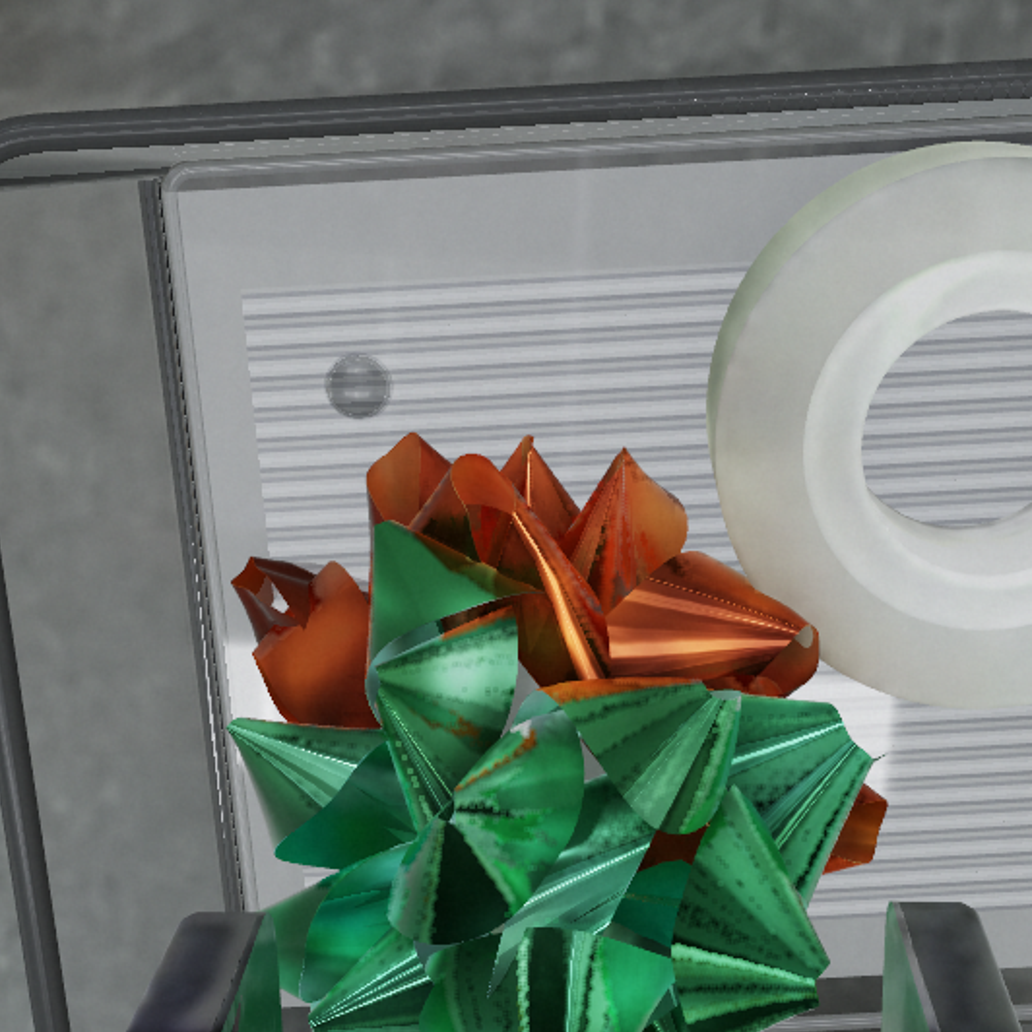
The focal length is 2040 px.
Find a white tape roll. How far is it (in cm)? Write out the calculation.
Position in the image: (914, 608)
Opposite edges: (989, 142), (989, 708)
Size in the image = 708 − 142 = 566 px
Real size ≈ 5.5 cm
Distance from the camera = focal length × real size / size in the image = 2040 × 5.5 / 566 = 19.8 cm
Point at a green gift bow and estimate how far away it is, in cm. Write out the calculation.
Position in the image: (633, 980)
Opposite edges: (252, 786), (797, 1015)
Size in the image = √((797 − 252)² + (1015 − 786)²) = 591 px
Real size ≈ 5.4 cm
Distance from the camera = focal length × real size / size in the image = 2040 × 5.4 / 591 = 18.6 cm
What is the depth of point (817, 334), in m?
0.192
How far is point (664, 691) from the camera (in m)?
0.171
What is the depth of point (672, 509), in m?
0.207
